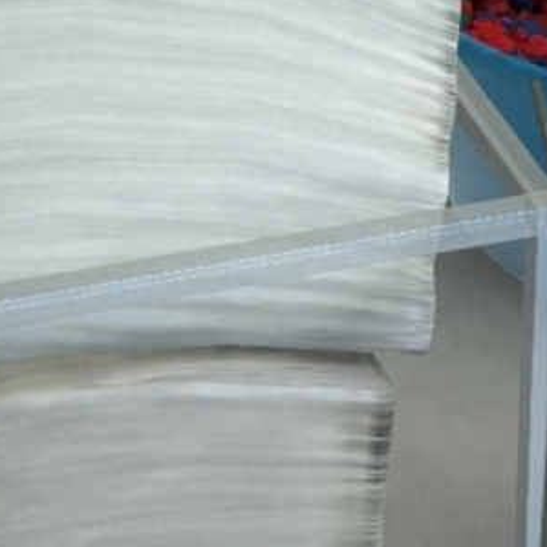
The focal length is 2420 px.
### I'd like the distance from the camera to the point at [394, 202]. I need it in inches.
8.2

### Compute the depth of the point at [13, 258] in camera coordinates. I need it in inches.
7.9

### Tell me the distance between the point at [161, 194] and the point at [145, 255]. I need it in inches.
0.2

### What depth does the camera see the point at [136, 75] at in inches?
7.6

